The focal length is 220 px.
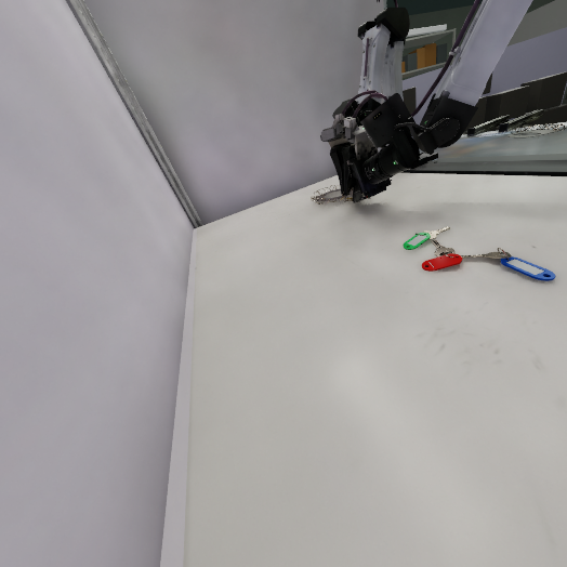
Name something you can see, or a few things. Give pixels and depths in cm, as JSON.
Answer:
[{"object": "blue tag", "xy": [514, 262], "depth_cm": 21.5}]

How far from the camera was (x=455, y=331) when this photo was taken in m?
0.19

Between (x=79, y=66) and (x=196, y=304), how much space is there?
1.753 feet

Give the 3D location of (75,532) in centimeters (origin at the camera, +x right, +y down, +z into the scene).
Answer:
(-9.3, 11.3, 13.2)

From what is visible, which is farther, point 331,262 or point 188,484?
point 331,262

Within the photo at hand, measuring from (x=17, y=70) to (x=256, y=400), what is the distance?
1.365 ft

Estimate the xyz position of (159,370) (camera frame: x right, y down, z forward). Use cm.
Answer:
(-11.9, 8.3, 25.5)

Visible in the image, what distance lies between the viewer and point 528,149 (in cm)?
46.9

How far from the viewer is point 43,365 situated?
14.8 cm

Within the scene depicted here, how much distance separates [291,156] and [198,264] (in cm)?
67.3

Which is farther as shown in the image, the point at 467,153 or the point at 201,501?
the point at 467,153

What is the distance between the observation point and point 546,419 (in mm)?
128

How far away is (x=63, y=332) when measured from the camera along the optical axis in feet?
0.55

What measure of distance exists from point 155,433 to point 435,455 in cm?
21.1

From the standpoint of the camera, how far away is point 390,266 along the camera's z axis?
0.964 ft

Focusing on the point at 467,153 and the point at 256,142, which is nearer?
the point at 467,153

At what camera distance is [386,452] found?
15.1cm

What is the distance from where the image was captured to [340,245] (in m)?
0.39
